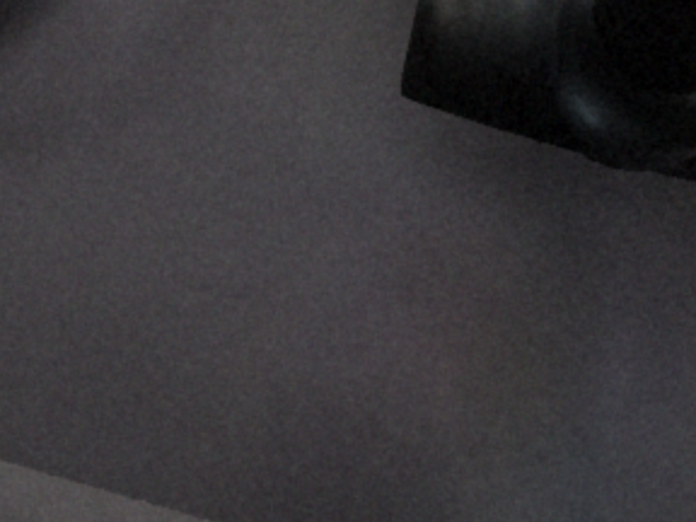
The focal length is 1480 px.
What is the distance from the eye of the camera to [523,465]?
214 millimetres

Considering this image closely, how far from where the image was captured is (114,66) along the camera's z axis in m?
0.22

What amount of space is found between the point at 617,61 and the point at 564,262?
0.03 meters

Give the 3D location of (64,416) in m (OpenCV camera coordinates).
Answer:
(-0.041, 0.022, 0.210)

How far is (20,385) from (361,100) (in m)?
0.07

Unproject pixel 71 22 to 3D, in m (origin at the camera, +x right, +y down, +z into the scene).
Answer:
(-0.041, -0.035, 0.218)

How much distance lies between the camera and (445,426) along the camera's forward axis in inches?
8.42

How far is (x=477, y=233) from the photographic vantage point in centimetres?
21.8

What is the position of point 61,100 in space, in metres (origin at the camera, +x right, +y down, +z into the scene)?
(-0.042, -0.024, 0.216)

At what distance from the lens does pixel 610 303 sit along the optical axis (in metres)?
0.22

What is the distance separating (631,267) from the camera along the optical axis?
21.9 cm

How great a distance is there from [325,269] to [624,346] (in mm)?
45

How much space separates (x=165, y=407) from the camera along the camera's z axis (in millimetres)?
211

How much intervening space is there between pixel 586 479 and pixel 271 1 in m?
0.08

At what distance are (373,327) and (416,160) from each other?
2.5 centimetres

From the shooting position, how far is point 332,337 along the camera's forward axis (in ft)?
0.70

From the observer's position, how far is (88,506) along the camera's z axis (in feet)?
0.68

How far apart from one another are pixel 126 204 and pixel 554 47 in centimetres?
6.5
